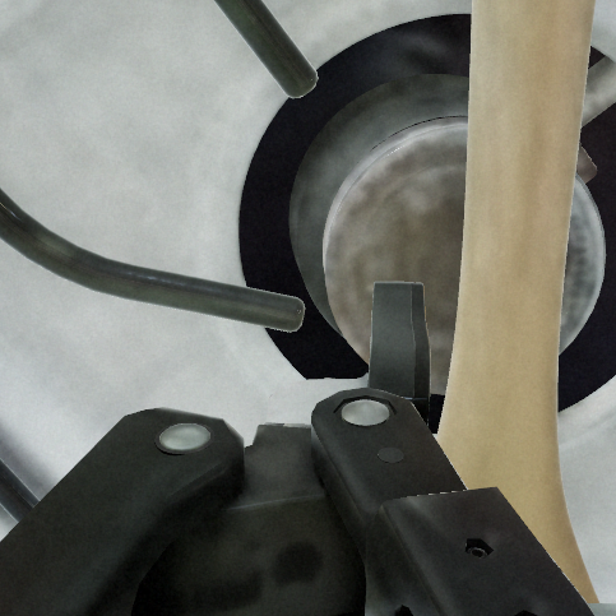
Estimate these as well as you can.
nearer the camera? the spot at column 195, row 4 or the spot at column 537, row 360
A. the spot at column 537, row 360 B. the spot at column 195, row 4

A

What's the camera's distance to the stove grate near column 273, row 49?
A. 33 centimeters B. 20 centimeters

B

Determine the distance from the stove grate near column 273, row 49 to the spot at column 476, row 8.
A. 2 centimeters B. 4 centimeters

B

